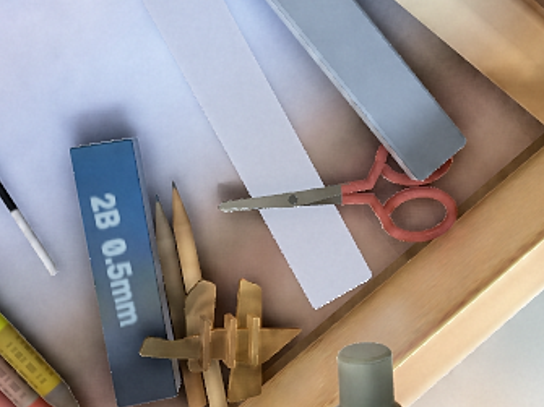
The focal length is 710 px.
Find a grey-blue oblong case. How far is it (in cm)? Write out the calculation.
Location: (336, 38)
Opposite edges: (330, 79), (384, 35)
Span in pixels = sqrt((384 - 330)**2 + (79 - 35)**2) = 70 px
Real span ~ 2.7 cm
Depth = focal length * real span / span in pixels = 710 * 2.7 / 70 = 27.4 cm
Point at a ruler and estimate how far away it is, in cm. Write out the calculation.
Location: (184, 15)
Opposite edges: (162, 38), (225, 4)
Span in pixels = sqrt((225 - 162)**2 + (38 - 4)**2) = 72 px
Real span ~ 2.8 cm
Depth = focal length * real span / span in pixels = 710 * 2.8 / 72 = 27.6 cm
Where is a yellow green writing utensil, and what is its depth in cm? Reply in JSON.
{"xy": [20, 352], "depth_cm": 26.9}
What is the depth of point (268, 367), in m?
0.294
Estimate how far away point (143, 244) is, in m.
0.269
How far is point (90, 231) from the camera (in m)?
0.266
